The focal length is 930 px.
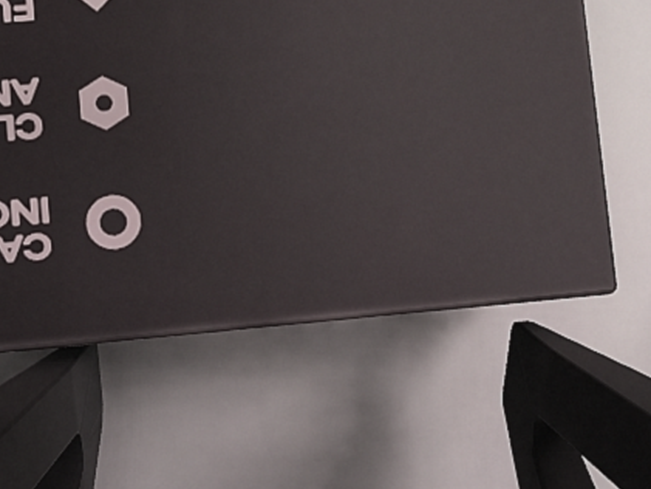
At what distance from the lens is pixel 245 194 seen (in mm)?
116

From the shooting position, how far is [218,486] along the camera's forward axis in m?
0.16

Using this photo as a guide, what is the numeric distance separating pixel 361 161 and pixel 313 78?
1.2cm

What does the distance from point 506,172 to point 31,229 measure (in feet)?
0.20

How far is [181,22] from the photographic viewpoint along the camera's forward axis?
11.6 centimetres

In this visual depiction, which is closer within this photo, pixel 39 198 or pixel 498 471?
pixel 39 198

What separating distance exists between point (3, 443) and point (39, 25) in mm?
53

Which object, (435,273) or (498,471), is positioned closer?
(435,273)

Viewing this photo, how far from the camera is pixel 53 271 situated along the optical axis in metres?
0.11

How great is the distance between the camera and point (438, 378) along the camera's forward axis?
0.544 feet

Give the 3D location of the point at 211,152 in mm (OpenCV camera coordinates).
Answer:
(-14, -12, 116)

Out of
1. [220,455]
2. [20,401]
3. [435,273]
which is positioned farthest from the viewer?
[220,455]

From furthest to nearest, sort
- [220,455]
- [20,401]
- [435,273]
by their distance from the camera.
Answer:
1. [220,455]
2. [435,273]
3. [20,401]

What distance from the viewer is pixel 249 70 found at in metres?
0.12

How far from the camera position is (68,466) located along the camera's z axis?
0.12 meters

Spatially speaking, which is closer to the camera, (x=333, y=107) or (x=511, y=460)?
(x=333, y=107)

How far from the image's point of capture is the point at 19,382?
10.6 cm

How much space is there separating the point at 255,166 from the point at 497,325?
68 millimetres

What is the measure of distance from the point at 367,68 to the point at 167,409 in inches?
2.86

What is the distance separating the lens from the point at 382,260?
11.9 cm

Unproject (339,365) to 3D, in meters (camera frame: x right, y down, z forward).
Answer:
(0.002, 0.021, 0.164)

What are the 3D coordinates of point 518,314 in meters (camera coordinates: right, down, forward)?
(0.034, 0.012, 0.168)

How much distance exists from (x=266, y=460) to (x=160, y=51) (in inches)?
3.06
